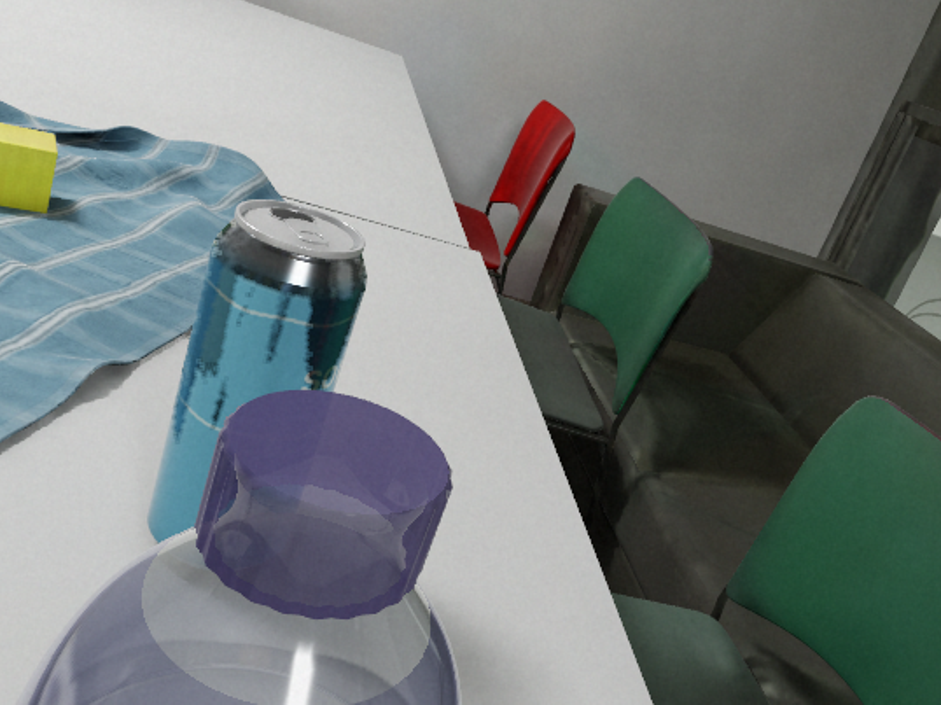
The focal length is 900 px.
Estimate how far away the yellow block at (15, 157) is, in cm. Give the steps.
Actual size ≈ 6.3 cm
Edges: (7, 206), (20, 128)
Size in pixels = √((20 − 7)² + (206 − 128)²) = 79 px
Distance = focal length × actual size ÷ size in pixels = 900 × 6.3 ÷ 79 = 71.8 cm
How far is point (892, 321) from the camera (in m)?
1.993
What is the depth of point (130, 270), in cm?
65.9
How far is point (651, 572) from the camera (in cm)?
135.6
